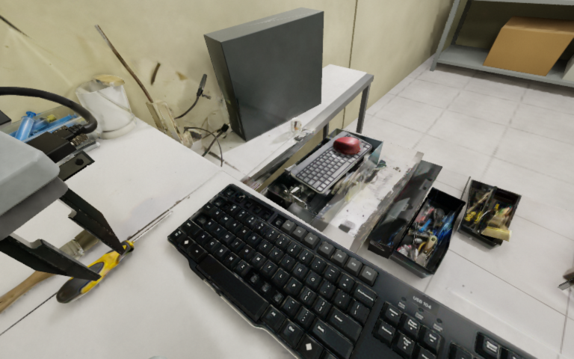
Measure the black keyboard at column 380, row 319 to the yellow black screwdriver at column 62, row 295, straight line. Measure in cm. roughly 37.8cm
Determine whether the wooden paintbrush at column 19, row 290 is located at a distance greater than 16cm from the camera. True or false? true
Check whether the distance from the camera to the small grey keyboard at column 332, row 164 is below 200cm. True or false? true
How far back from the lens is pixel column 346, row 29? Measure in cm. roughly 119.9cm
